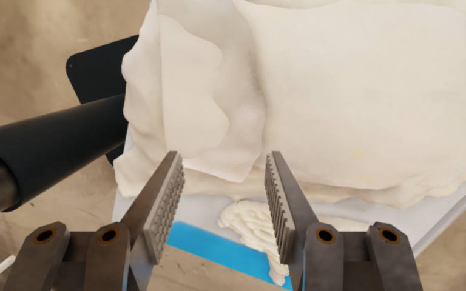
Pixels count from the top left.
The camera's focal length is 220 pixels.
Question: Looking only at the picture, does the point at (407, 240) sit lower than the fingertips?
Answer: Yes.

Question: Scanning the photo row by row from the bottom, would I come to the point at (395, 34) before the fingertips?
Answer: No.

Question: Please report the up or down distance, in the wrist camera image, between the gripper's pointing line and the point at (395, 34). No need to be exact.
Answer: Roughly 3 in up.

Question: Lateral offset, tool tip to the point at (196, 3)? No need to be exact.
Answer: It's 1 in left.

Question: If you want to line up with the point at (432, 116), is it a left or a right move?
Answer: Should be right.

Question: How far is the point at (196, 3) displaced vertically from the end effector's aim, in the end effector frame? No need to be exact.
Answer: You need 4 in up.

